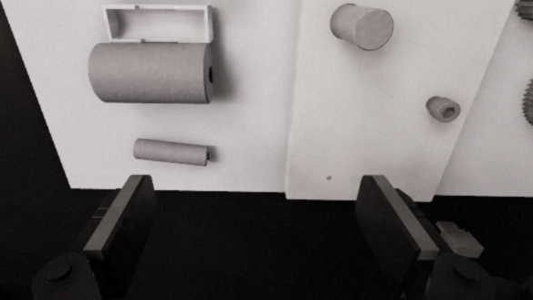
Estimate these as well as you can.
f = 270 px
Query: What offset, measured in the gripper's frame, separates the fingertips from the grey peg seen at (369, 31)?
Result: right 4.5 cm, up 5.9 cm, forward 2.2 cm
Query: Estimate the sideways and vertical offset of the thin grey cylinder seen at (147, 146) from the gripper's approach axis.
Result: left 7.0 cm, down 1.8 cm
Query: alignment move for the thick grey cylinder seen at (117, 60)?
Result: left 6.9 cm, up 4.2 cm
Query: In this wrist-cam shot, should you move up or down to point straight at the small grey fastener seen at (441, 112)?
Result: up
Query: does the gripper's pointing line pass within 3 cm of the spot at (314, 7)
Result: no
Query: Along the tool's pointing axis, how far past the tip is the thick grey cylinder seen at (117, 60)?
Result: 4.5 cm
